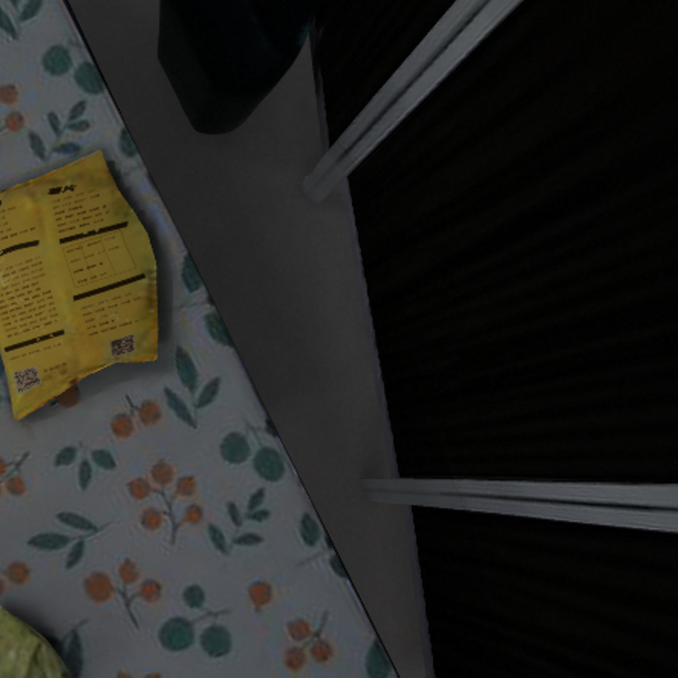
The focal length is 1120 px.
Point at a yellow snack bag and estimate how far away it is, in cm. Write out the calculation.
Position in the image: (32, 276)
Opposite edges: (38, 177), (93, 371)
Span in the image = √((93 − 38)² + (371 − 177)²) = 202 px
Physical span ≈ 20.4 cm
Distance = focal length × physical span ÷ span in the image = 1120 × 20.4 ÷ 202 = 113.1 cm
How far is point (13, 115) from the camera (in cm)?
114.7
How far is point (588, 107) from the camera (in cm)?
100.3
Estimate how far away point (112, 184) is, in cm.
113.1
